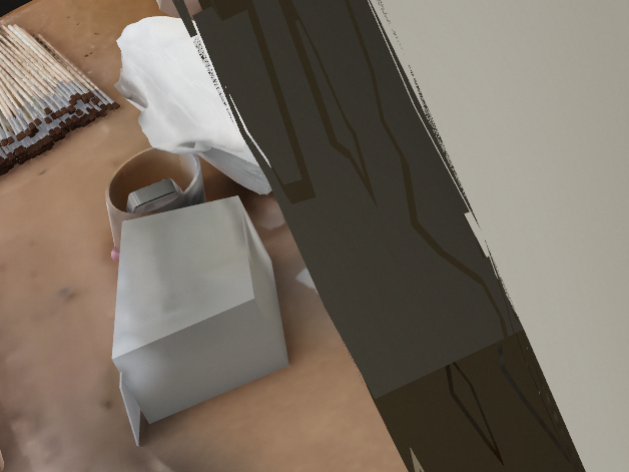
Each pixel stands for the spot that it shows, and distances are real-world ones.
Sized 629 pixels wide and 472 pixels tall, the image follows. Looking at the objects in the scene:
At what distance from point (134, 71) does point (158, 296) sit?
0.290 meters

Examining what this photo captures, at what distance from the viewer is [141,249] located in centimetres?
239.1

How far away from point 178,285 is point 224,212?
3.34 inches

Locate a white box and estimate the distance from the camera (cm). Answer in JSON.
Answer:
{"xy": [191, 335], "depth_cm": 230.5}

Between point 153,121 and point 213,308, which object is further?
point 153,121

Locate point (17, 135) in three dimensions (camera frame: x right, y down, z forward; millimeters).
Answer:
(-285, -96, 2673)

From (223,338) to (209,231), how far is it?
108 mm

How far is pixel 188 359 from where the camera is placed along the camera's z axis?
2320 mm

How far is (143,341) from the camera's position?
230.5cm

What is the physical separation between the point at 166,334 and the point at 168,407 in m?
0.079

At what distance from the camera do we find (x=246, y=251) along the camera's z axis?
2.340m

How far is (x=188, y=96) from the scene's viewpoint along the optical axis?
2.482 m

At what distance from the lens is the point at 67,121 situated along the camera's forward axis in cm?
268.1

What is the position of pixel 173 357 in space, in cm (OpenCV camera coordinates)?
(-11.7, 10.1, 231.5)

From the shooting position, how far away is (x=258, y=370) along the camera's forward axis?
2.344 metres

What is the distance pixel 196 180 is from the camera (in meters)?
2.465

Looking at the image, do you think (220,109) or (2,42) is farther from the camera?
(2,42)

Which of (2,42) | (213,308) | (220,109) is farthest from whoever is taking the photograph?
(2,42)
